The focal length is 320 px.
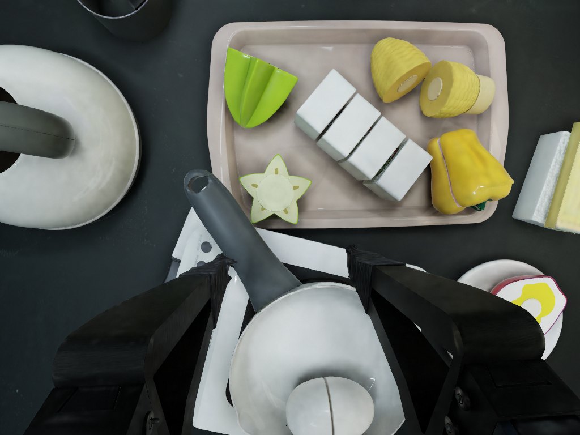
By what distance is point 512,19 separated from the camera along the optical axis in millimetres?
247

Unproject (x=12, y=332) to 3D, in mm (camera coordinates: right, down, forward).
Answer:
(-221, 92, 254)

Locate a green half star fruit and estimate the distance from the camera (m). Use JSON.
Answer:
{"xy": [251, 80], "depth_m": 0.199}

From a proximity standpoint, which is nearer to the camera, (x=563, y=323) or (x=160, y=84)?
(x=160, y=84)

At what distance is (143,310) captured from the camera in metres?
0.087

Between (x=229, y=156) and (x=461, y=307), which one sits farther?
(x=229, y=156)

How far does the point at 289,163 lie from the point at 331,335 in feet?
0.430

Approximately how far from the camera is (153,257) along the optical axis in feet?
0.829

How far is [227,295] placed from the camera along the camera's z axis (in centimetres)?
22.4

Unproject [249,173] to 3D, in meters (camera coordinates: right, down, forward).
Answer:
(-0.031, -0.034, 0.247)

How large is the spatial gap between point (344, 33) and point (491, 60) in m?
0.111

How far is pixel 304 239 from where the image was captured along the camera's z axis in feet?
0.728

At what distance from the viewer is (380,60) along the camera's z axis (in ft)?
0.716

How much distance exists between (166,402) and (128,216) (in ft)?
0.605

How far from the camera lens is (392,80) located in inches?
8.39

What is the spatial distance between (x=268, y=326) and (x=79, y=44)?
0.248m

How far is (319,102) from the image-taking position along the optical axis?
20.9 cm
